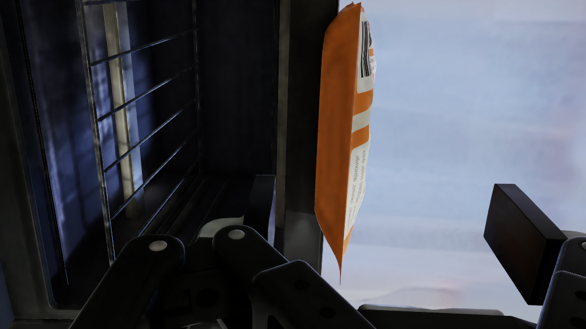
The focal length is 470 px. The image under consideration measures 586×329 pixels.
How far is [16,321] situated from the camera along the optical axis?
27.5cm

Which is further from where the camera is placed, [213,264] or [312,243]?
[312,243]

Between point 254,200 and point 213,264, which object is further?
point 254,200

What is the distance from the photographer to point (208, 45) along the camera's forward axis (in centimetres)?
42.0

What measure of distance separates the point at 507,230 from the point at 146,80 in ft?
1.15

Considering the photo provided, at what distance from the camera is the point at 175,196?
1.340ft

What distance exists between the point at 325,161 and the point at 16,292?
0.20m

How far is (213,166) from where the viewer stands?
46.3cm

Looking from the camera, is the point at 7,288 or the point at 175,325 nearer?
the point at 175,325

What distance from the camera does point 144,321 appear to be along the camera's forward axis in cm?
9.4

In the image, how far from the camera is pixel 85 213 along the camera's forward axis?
0.33m

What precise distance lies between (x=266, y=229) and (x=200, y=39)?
1.084ft

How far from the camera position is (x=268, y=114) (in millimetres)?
439

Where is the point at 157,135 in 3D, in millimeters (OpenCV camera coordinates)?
(-131, -28, 456)

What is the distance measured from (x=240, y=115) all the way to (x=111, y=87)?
0.403 feet

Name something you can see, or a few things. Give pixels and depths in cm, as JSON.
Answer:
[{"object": "orange snack bag", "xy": [341, 44], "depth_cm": 18.8}]

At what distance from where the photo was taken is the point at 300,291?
0.09 meters

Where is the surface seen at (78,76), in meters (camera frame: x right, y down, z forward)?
(-0.141, -0.058, 0.309)
